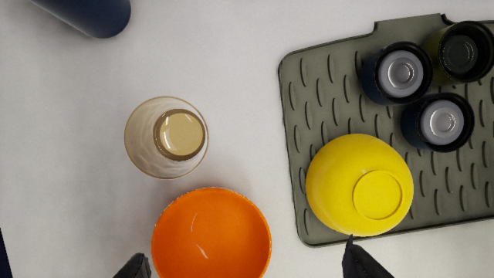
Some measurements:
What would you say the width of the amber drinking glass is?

Around 7.5 cm

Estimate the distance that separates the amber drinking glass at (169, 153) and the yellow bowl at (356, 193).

Around 20.0 cm

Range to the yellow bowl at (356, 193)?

Around 27.4 cm

